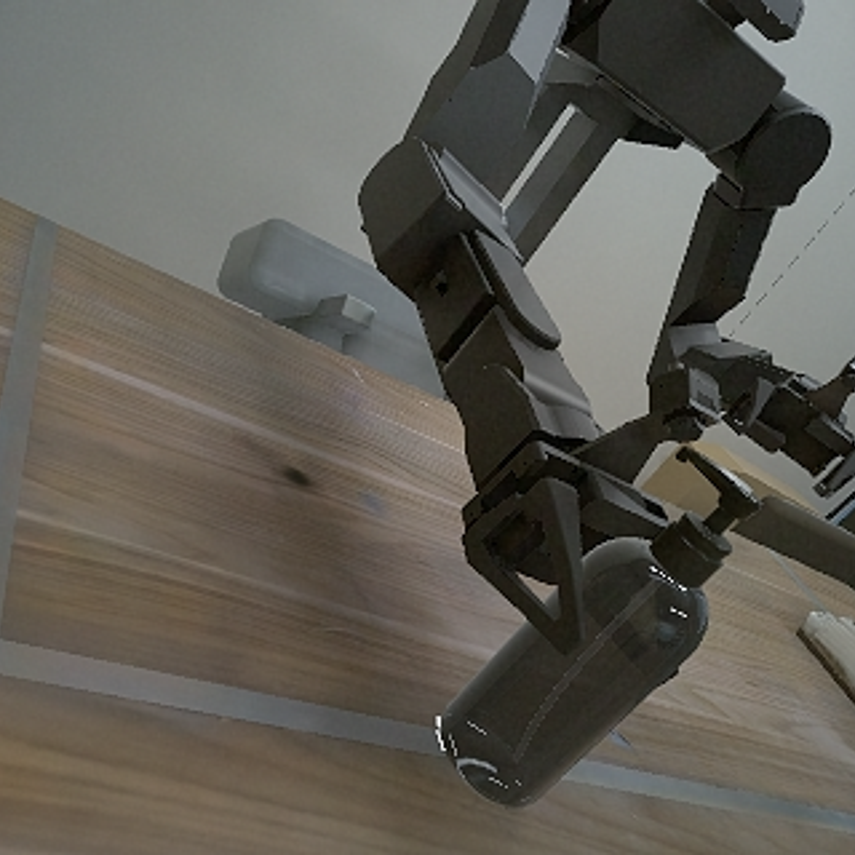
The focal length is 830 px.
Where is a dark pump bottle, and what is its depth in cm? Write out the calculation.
Position in the image: (517, 706)
Opposite edges: (471, 787), (747, 484)
Size in pixels = √((747 − 471)² + (787 − 484)²) = 410 px
Real size ≈ 19.9 cm
Distance from the camera = focal length × real size / size in pixels = 830 × 19.9 / 410 = 40.3 cm
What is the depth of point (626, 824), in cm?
49.1
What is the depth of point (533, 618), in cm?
40.3
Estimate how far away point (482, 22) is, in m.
0.829
